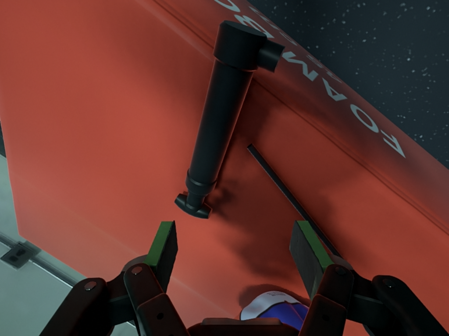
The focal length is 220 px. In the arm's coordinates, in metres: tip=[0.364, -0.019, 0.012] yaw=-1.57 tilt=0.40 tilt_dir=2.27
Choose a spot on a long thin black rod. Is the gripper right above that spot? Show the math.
Long thin black rod: pixel (330, 248)
Where the gripper would land: (257, 160)
Gap right in the image ≈ 0.097 m
Gap up in the image ≈ -0.104 m
Image right, in the arm's axes = (cos(yaw), sin(yaw)) = (cos(-1.57), sin(-1.57)) = (0.001, -1.000)
Image up, in the arm's axes = (-sin(yaw), cos(yaw)) = (1.000, 0.001)
Move = gap right · image right + gap up · image up = 0.097 · (0.001, -1.000) + (-0.104) · (1.000, 0.001) = (-0.104, -0.097) m
Target = tip + move = (0.364, -0.019) + (-0.104, -0.097) = (0.260, -0.116) m
Length of the move = √((-0.104)² + (-0.097)²) = 0.142 m
Lined up (within 0.02 m)? 0.142 ≥ 0.02, so no
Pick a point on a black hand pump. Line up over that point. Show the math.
Black hand pump: pixel (232, 55)
Where the gripper would land: (257, 160)
Gap right in the image ≈ -0.020 m
Gap up in the image ≈ 0.100 m
Image right, in the arm's axes = (cos(yaw), sin(yaw)) = (cos(-1.57), sin(-1.57)) = (0.001, -1.000)
Image up, in the arm's axes = (-sin(yaw), cos(yaw)) = (1.000, 0.001)
Move = gap right · image right + gap up · image up = -0.020 · (0.001, -1.000) + 0.100 · (1.000, 0.001) = (0.100, 0.020) m
Target = tip + move = (0.364, -0.019) + (0.100, 0.020) = (0.464, 0.001) m
Length of the move = √(0.100² + 0.020²) = 0.102 m
Lined up before the move (within 0.02 m)? 0.102 ≥ 0.02, so no
